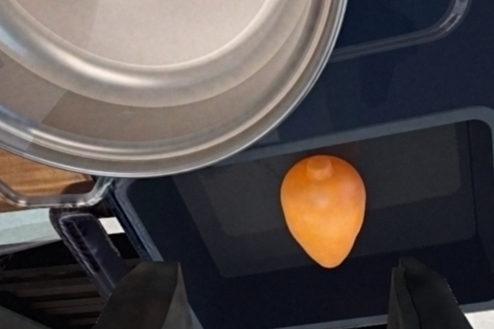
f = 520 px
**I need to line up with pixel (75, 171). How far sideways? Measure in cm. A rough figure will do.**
It's 5 centimetres left.

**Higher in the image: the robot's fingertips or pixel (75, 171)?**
In the image, pixel (75, 171) appears higher than the robot's fingertips.

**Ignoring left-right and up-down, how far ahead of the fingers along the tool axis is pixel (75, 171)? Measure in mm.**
12 millimetres forward.

